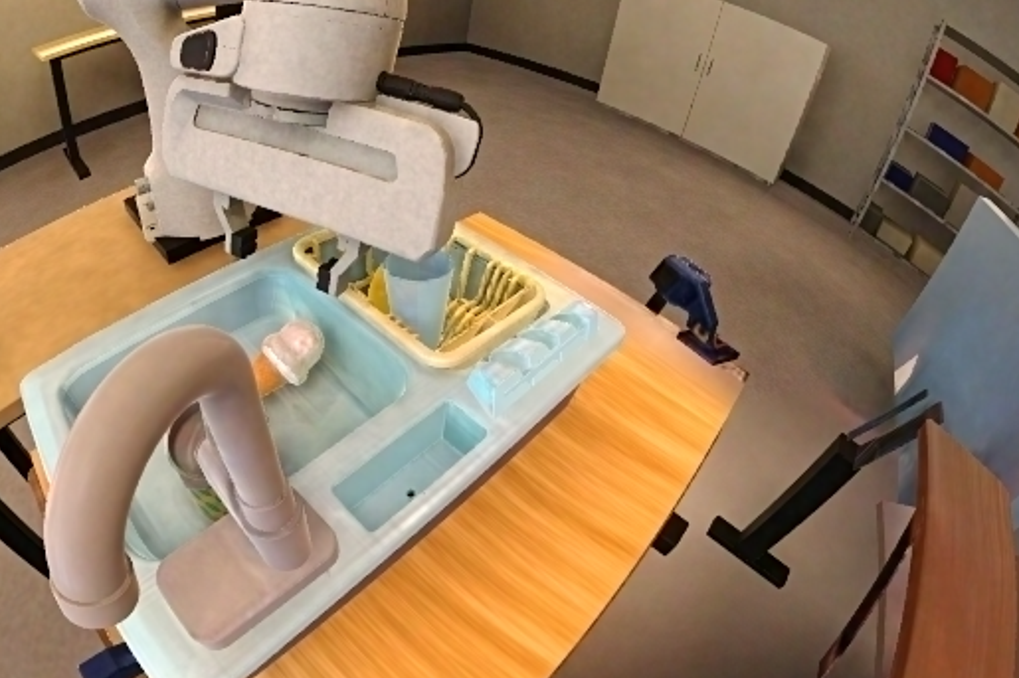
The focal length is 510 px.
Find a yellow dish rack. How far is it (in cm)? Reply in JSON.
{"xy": [509, 311], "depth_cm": 41.7}
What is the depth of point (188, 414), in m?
0.280
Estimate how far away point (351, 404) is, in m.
0.368
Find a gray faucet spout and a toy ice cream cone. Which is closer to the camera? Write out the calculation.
Gray faucet spout: at (121, 451), depth: about 8.3 cm
Toy ice cream cone: at (307, 342), depth: about 35.0 cm
Comparison: 8.3 < 35.0
Answer: gray faucet spout
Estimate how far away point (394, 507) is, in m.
0.296
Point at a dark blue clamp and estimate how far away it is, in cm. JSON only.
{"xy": [685, 277], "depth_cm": 48.2}
